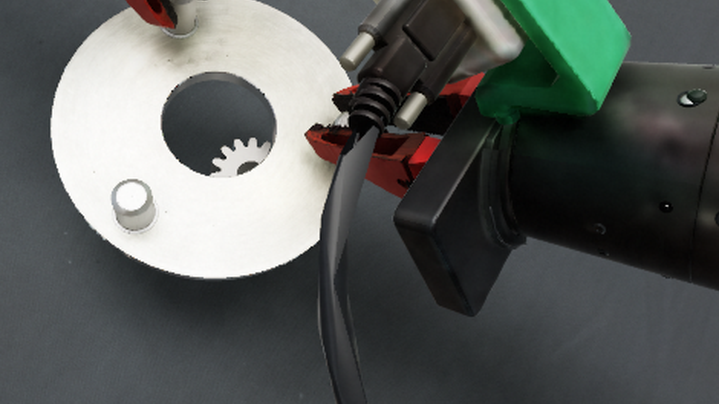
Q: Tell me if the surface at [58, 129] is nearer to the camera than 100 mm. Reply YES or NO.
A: NO
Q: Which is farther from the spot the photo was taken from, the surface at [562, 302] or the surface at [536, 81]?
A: The farther one is the surface at [562, 302].
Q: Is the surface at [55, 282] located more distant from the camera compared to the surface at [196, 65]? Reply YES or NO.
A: YES
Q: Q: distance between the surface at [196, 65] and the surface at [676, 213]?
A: About 193 mm.
